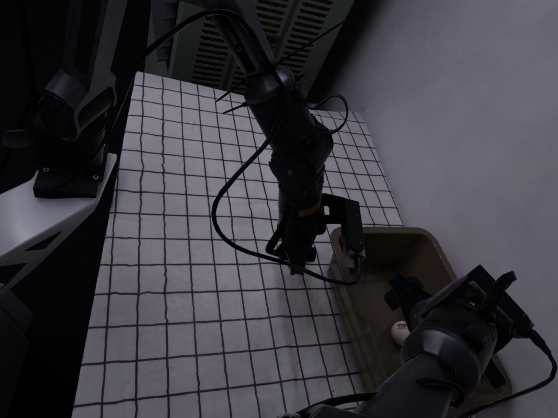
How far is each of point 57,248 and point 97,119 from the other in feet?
3.015

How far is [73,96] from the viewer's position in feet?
1.547

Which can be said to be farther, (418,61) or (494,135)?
(418,61)

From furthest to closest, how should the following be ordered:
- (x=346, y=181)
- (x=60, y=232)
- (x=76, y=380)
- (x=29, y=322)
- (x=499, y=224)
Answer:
(x=76, y=380) → (x=29, y=322) → (x=346, y=181) → (x=499, y=224) → (x=60, y=232)

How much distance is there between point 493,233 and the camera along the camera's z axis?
0.654 meters

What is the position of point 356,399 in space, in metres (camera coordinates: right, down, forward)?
(0.047, 0.115, 0.234)

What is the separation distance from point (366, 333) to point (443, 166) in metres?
0.402

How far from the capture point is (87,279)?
49.74 inches

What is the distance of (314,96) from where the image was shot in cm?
142.2

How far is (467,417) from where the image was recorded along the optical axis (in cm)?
37.1

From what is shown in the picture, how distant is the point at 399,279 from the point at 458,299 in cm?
18.4

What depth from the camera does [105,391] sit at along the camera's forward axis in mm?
476

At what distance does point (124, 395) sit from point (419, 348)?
37.7cm

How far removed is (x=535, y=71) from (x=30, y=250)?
842 millimetres

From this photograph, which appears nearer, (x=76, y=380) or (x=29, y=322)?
(x=29, y=322)

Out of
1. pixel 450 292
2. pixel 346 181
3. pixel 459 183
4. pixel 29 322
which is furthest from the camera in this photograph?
pixel 29 322

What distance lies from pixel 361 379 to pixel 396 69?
73.3 cm

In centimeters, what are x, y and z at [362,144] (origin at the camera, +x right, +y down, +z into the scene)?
(21.2, -16.5, 99.0)

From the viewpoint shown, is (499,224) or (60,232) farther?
(499,224)

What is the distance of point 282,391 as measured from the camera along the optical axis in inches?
21.72

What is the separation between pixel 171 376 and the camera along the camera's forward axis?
1.680ft

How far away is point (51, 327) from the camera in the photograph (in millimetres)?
1144

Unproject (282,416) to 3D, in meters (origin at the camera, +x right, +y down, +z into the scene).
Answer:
(0.002, 0.111, 0.206)
